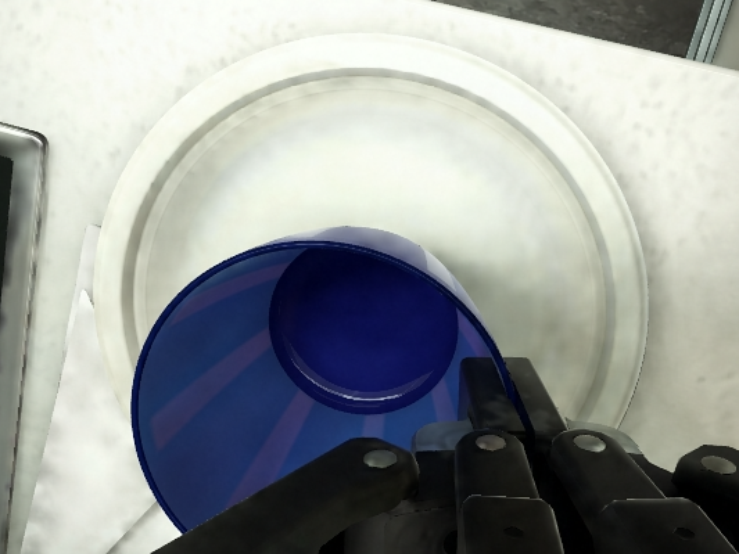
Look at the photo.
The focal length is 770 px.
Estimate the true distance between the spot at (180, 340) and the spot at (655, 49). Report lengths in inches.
Approximately 40.8 inches.

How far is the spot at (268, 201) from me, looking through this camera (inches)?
Approximately 10.1 inches.

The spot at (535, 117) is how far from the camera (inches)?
Approximately 8.8 inches.

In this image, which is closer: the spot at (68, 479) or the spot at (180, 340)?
The spot at (180, 340).

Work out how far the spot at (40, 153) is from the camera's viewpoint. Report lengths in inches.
Approximately 10.7 inches.

